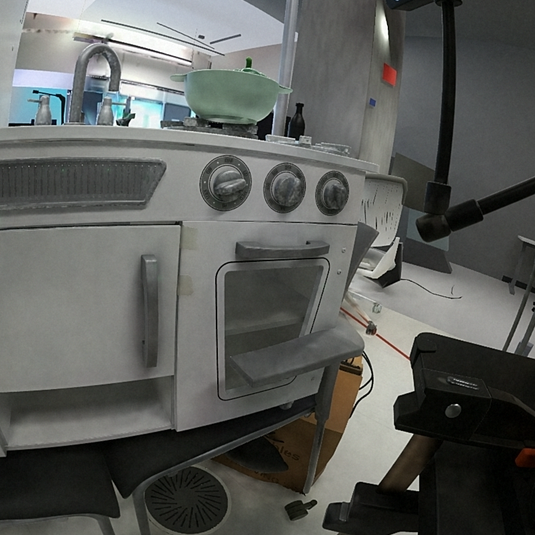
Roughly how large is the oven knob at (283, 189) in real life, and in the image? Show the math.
Real size ~ 3.0 cm
Endpoints: (273, 189), (301, 191)
Size in the image = sqrt((301 - 273)**2 + (191 - 189)**2) = 28 px
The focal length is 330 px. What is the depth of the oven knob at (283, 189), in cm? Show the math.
Distance from the camera = focal length * real size / size in the image = 330 * 3.0 / 28 = 35.4 cm
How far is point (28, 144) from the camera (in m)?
0.226
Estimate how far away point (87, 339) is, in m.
0.311
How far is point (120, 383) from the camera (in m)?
0.480
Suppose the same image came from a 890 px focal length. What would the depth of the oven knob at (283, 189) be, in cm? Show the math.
Distance from the camera = focal length * real size / size in the image = 890 * 3.0 / 28 = 95.4 cm
